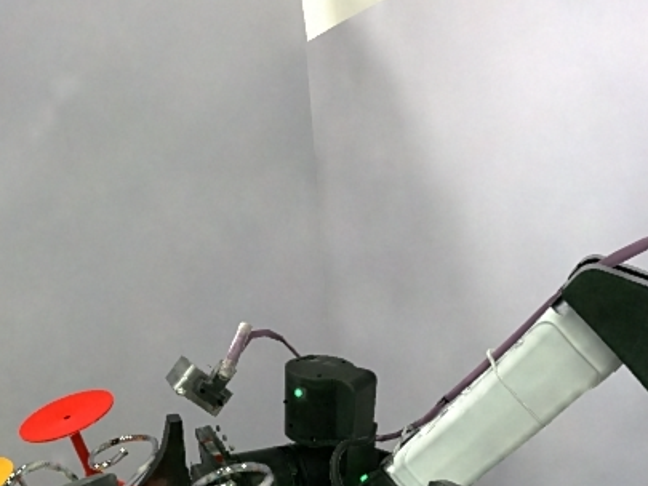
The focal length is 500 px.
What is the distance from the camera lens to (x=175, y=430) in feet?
1.25

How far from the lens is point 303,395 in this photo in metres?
0.36

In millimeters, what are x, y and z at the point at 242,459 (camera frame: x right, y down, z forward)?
(-63, 170, 359)

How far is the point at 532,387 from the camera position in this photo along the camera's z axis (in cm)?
27.7

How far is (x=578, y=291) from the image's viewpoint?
0.24 m

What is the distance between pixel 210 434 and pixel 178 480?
0.231 feet

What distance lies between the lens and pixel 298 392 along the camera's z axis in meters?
0.36

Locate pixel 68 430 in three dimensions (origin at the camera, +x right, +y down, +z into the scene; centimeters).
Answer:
(-16.4, 11.9, 27.2)

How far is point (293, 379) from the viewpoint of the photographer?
0.37 meters

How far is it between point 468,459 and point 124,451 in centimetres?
23.5

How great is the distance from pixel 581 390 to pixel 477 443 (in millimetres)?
79

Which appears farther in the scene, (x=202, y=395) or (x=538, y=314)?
(x=202, y=395)

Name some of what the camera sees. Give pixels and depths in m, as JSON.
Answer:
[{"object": "red wine glass", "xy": [74, 410], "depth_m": 0.309}]

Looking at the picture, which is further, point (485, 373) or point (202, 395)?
point (202, 395)

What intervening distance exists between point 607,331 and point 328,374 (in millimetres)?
208

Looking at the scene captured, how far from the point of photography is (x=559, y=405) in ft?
0.88

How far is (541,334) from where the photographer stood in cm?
27.1
